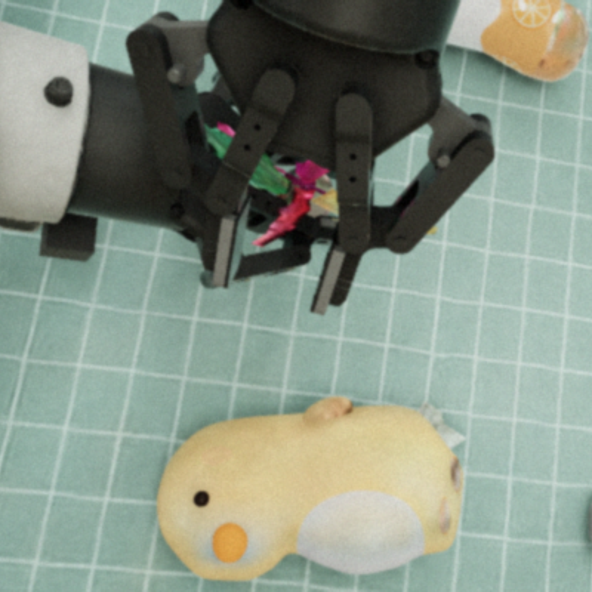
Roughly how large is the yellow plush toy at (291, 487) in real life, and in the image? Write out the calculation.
Physical size ≈ 20.1 cm
Edges: (158, 494), (463, 479)
Apparent size = √((463 − 158)² + (494 − 479)²) = 305 px
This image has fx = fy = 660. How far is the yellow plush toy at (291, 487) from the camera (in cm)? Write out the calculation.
Depth = focal length × physical size ÷ apparent size = 660 × 20.1 ÷ 305 = 43.5 cm
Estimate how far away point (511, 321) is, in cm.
56.3
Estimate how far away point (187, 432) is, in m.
0.501
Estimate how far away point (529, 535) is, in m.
0.530
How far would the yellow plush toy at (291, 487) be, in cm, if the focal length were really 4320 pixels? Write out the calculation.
Depth = focal length × physical size ÷ apparent size = 4320 × 20.1 ÷ 305 = 284.7 cm
